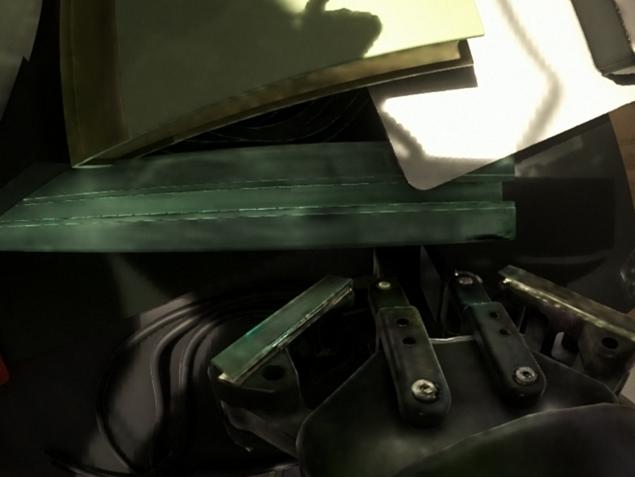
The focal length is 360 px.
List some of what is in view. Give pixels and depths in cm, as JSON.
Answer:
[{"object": "cable coil", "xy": [193, 312], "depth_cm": 17.9}]

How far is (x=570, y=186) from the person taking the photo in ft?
0.56

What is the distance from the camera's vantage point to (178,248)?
13.2 centimetres

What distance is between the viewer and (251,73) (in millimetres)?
87

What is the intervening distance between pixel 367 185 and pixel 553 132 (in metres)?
0.08

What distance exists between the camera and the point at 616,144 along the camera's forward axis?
16.4 cm

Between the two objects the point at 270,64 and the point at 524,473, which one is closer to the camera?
the point at 524,473

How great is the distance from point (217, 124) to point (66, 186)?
0.08m

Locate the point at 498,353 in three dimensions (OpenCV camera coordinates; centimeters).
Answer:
(4.6, 3.0, 8.1)

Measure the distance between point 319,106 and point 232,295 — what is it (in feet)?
0.33

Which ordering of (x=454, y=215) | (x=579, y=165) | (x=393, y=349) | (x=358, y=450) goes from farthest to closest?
(x=579, y=165), (x=454, y=215), (x=393, y=349), (x=358, y=450)

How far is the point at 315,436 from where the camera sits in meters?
0.07

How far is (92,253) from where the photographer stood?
177mm

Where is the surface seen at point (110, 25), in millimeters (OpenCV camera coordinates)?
(-72, -71, 93)

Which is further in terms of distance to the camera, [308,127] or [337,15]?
[308,127]

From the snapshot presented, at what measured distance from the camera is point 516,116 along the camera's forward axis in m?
0.11

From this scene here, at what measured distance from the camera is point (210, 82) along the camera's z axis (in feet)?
0.29

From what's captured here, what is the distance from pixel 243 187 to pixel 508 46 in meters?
0.12
